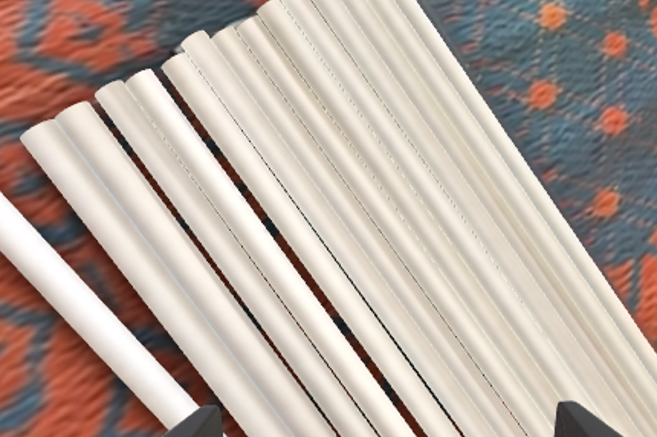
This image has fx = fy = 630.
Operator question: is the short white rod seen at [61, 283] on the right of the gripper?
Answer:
No.
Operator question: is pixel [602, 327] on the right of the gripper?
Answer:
Yes.
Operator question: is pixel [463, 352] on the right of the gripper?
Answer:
Yes.
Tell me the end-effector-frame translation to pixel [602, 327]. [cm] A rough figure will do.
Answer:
12 cm right, then 13 cm down, then 21 cm forward.
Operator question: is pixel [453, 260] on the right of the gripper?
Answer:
Yes.
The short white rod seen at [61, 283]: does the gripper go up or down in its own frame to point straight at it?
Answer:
Down.
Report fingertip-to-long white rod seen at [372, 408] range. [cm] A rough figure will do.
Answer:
19 cm.
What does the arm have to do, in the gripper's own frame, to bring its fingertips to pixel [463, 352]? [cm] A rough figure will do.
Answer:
4 cm right, then 11 cm down, then 18 cm forward.
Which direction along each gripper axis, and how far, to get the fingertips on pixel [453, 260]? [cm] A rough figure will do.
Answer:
3 cm right, then 7 cm down, then 20 cm forward.
